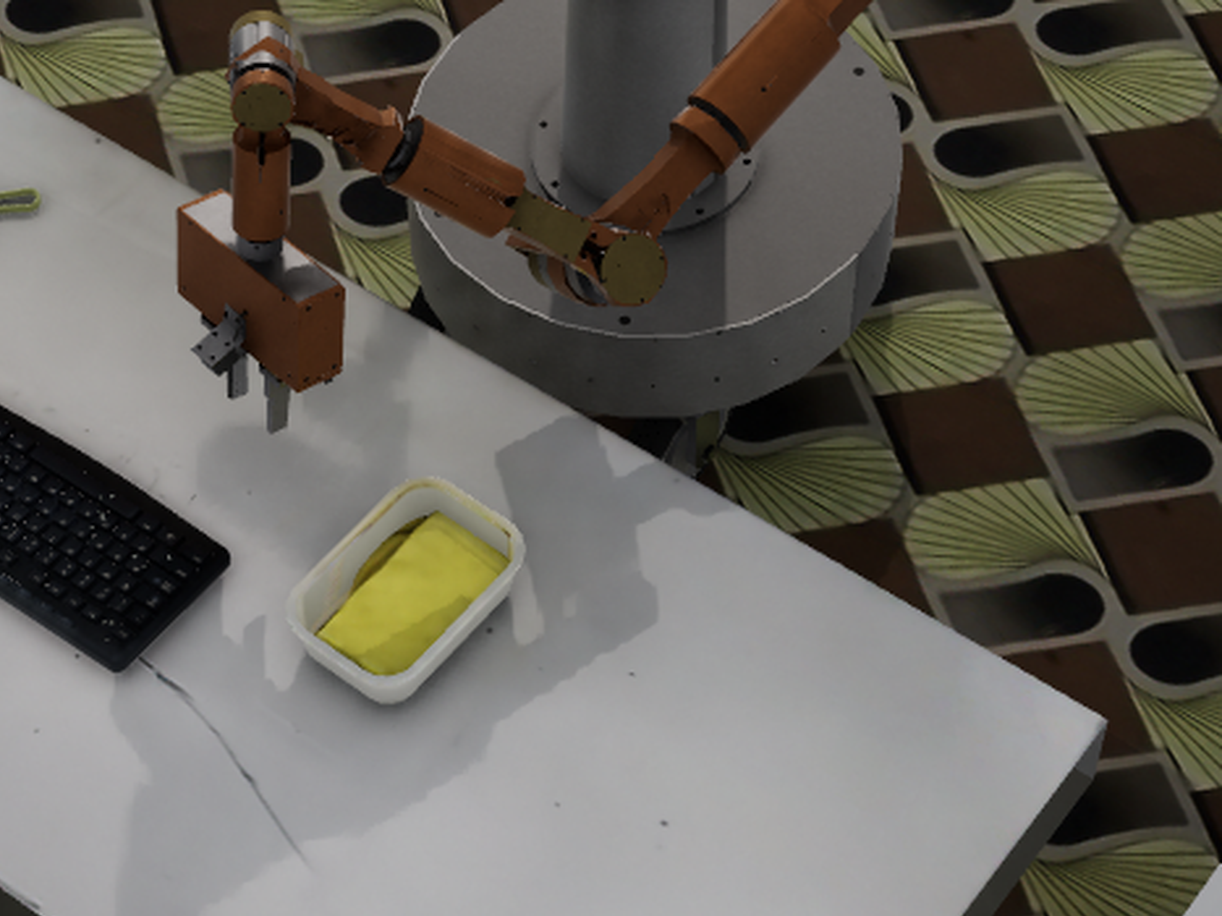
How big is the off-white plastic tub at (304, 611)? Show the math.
Physical size: about 18.1 cm
Edges: (326, 667), (486, 506)
Size in pixels = sqrt((486 - 326)^2 + (667 - 506)^2) = 227 px
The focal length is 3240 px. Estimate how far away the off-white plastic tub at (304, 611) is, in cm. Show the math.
Depth = focal length * physical size / size in pixels = 3240 * 18.1 / 227 = 258.3 cm
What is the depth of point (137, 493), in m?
2.628
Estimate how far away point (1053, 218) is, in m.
3.895
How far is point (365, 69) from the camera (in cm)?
409.4
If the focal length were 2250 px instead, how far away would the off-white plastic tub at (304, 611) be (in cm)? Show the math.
Depth = focal length * physical size / size in pixels = 2250 * 18.1 / 227 = 179.4 cm
